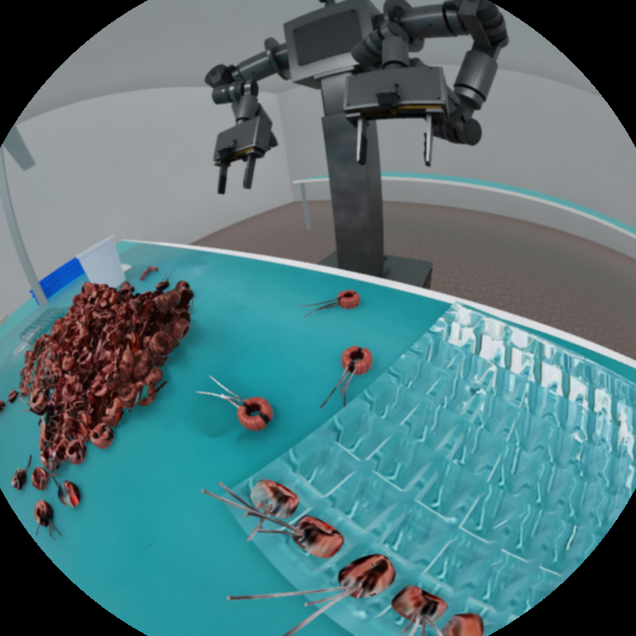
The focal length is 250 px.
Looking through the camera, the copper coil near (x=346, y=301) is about 287 mm away.
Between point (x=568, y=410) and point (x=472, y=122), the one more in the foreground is point (x=568, y=410).
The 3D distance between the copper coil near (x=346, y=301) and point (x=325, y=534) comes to 237 mm.
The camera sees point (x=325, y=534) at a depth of 85 mm.
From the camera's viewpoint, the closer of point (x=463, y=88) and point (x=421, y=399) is point (x=421, y=399).
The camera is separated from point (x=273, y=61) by 538 mm.
